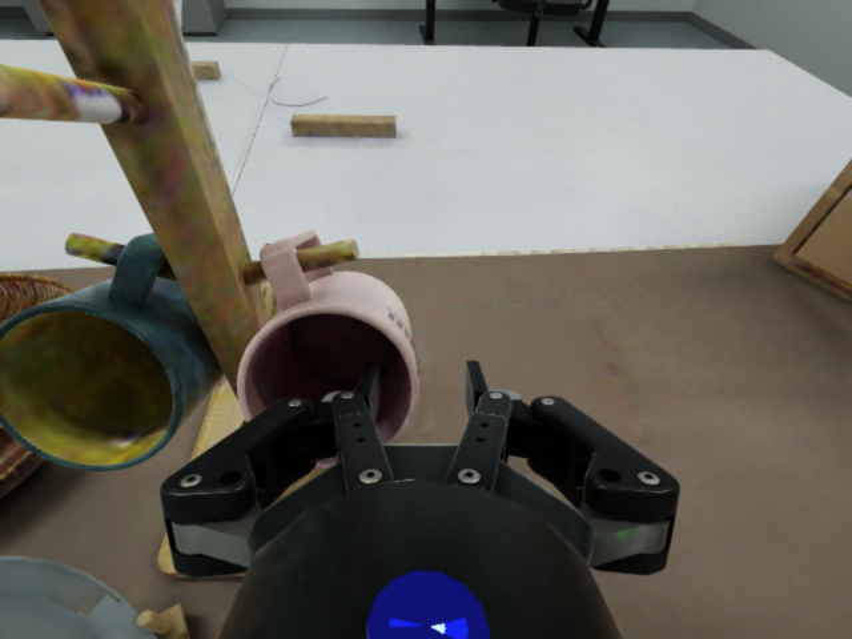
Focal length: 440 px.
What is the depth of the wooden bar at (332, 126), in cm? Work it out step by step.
Physical size ≈ 17.5 cm
Edge pixels: (291, 126), (396, 126)
Apparent size = 396 − 291 = 105 px
Distance from the camera = focal length × physical size ÷ apparent size = 440 × 17.5 ÷ 105 = 73.3 cm
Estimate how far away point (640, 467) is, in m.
0.122
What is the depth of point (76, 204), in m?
0.609
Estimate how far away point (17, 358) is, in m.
0.198
